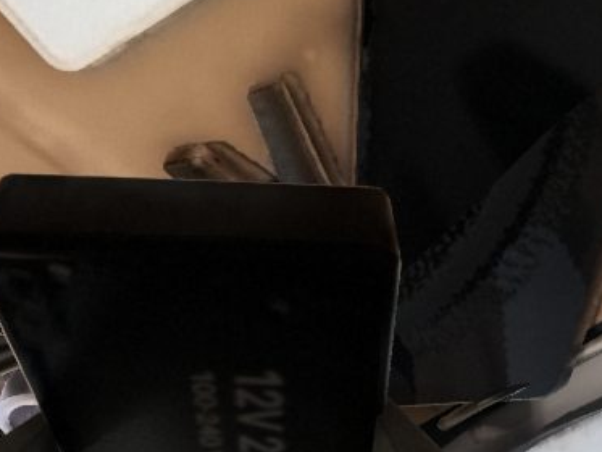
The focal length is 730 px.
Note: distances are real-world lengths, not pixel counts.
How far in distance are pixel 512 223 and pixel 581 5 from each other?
61mm

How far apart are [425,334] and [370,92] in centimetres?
8.7

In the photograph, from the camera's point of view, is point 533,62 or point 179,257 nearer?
point 179,257

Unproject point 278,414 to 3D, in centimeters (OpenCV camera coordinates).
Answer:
(-0.4, 3.1, 11.7)

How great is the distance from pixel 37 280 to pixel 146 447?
0.038m

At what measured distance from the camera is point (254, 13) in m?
0.185

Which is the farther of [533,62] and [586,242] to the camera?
[586,242]

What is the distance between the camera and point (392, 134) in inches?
7.61

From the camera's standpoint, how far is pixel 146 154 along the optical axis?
0.680ft

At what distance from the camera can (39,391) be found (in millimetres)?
113

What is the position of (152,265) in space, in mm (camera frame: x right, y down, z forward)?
(-20, 5, 99)

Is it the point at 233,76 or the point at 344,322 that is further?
the point at 233,76

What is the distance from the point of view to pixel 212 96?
0.648 ft

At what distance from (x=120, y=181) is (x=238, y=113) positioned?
94 mm

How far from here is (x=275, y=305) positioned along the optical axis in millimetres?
103

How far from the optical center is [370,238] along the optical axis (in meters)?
0.102

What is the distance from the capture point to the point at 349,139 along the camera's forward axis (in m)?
0.205
